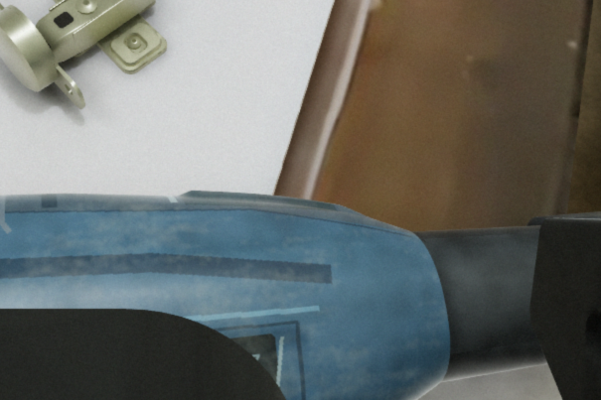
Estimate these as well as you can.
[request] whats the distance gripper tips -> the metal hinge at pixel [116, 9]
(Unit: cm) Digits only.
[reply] 22
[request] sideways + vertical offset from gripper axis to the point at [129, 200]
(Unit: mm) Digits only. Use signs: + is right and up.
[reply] (-16, -33)
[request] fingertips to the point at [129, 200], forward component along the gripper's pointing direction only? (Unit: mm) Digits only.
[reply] 112
